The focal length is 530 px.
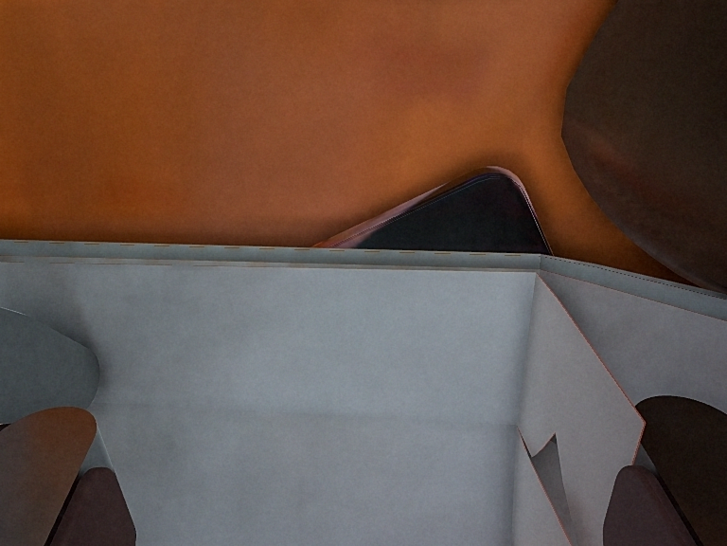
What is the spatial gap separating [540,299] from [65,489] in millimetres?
115

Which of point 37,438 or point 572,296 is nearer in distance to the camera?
point 37,438

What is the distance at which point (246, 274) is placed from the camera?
15.5 centimetres

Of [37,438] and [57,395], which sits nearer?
[37,438]

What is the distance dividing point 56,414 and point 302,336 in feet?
0.23

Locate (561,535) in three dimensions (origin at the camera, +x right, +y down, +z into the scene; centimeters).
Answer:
(4.6, 6.0, 12.3)

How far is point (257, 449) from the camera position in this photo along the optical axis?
0.595 feet

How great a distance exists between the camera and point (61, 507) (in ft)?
0.29

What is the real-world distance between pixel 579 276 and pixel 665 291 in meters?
0.02

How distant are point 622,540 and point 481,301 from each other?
6.7cm

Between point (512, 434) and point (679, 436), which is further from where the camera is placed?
point (512, 434)

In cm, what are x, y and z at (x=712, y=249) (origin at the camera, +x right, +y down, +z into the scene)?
(7.1, -0.5, 10.8)

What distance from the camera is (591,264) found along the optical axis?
141 mm

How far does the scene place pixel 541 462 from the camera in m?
0.17

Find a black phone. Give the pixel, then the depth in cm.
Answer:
(467, 205), 14.3 cm

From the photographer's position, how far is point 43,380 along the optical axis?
15.0 centimetres

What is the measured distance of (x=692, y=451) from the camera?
95mm

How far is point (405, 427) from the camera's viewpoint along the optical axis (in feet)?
0.57
